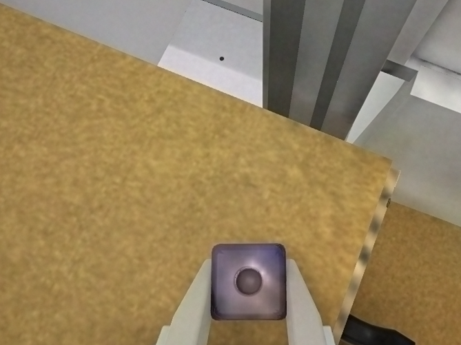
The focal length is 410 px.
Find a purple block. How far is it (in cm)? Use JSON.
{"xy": [245, 294], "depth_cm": 18.1}
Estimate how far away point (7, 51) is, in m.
0.29
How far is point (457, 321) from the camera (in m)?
0.46
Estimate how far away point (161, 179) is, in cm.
27.0
